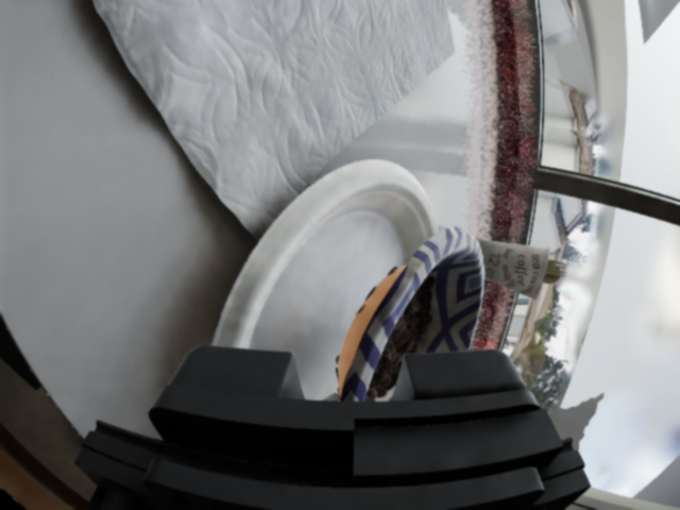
Point (x=290, y=128) and the patterned paper bowl located at (x=448, y=291): distance? Give it in cm. Roughly is fine. Spell it out.
Fifteen centimetres.
The red tinsel garland located at (x=506, y=230) and the coffee cup located at (x=511, y=272): distance? Give it in cm. Roughly is fine. Spell it out.
Thirteen centimetres.
Point (x=408, y=325) and point (x=254, y=118): distance? Give it in cm. Roughly is fine. Spell it out.
Fifteen centimetres.
Point (x=131, y=128) and point (x=206, y=98): distance? Give it in cm. Roughly is fine. Spell it out.
Three centimetres.
Point (x=389, y=125) and point (x=282, y=255): distance? Give it in cm. Roughly is fine. Spell it out.
Thirteen centimetres.
Which is the more distant of the patterned paper bowl located at (x=448, y=291) and the red tinsel garland located at (x=506, y=230)?
The red tinsel garland.
